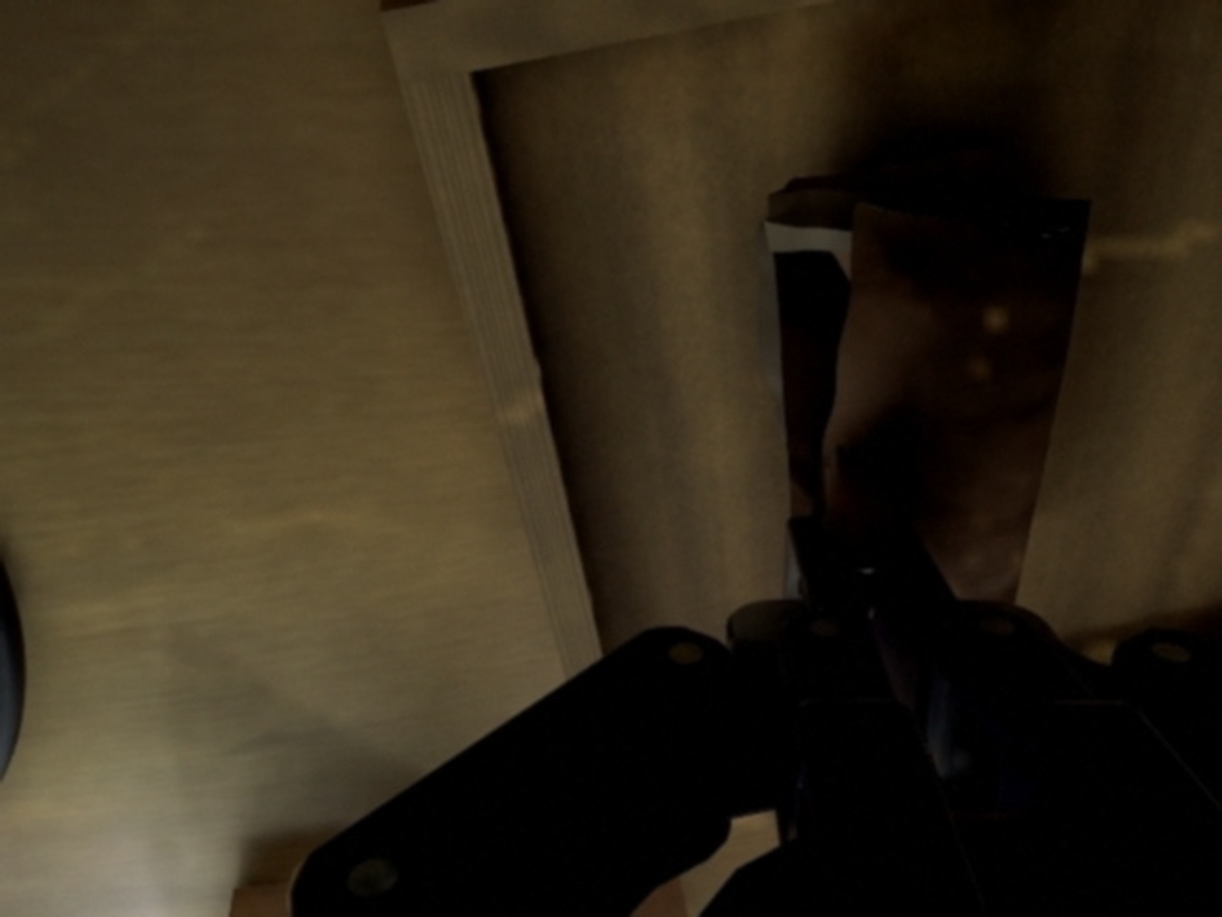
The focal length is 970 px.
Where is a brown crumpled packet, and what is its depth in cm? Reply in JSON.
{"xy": [953, 329], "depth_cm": 13.7}
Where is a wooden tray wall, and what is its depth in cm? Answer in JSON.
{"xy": [503, 365], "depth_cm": 14.0}
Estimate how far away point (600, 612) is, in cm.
20.4
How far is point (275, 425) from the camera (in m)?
0.17
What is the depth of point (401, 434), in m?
0.18
